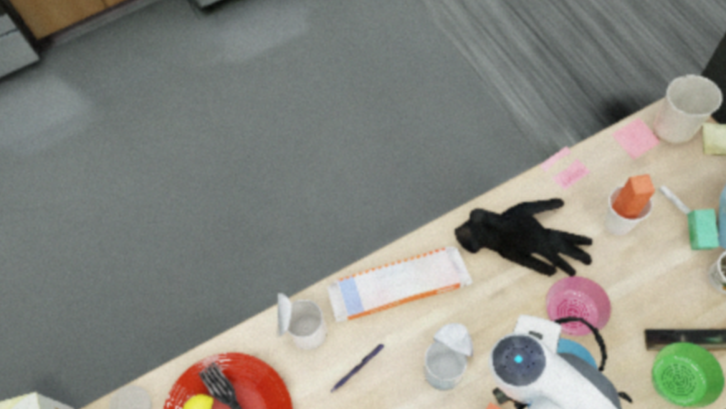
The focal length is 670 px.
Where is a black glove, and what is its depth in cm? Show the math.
Position in the image: (480, 229)
Endpoints: (456, 236), (590, 236)
Size in the image = 590 − 456 = 134 px
Real size ≈ 26.6 cm
Distance = focal length × real size ÷ size in the image = 670 × 26.6 ÷ 134 = 133.0 cm
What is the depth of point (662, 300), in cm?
131.4
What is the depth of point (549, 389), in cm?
85.9
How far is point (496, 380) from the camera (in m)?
0.888
